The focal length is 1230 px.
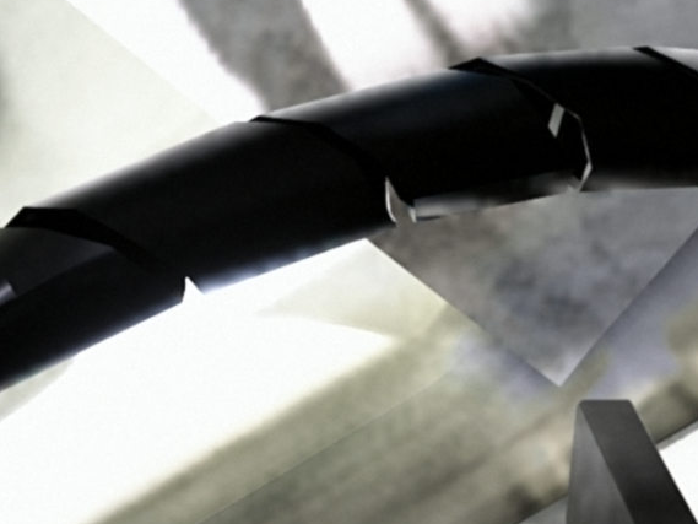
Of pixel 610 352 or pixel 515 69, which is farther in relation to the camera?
pixel 610 352

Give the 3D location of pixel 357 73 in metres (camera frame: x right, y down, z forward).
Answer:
(0.001, -0.031, 0.201)

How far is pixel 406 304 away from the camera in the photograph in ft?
0.822

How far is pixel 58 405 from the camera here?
31.3 centimetres

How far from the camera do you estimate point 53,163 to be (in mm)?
397

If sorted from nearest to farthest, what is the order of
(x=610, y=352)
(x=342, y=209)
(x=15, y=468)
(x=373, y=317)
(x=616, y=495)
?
(x=342, y=209), (x=616, y=495), (x=610, y=352), (x=373, y=317), (x=15, y=468)

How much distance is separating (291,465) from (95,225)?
16.1 cm

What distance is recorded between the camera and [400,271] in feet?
0.870

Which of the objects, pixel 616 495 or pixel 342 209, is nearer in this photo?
pixel 342 209

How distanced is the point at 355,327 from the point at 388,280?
16 mm

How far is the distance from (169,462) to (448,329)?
6.5 cm

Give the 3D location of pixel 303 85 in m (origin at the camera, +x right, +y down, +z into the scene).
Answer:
(-0.007, -0.029, 0.201)

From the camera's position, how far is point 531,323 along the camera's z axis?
0.214 m

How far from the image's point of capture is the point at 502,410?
0.744ft

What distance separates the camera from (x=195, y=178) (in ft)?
0.228

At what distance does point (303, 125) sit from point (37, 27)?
1.084 ft

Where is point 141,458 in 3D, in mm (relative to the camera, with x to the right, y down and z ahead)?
(-44, 42, 261)

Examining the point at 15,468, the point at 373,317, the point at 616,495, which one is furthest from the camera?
the point at 15,468

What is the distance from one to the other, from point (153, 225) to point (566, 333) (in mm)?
156

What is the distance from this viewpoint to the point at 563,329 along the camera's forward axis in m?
0.215

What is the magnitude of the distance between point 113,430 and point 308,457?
0.069 meters

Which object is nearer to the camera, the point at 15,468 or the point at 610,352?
the point at 610,352

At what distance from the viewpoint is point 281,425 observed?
0.238 meters
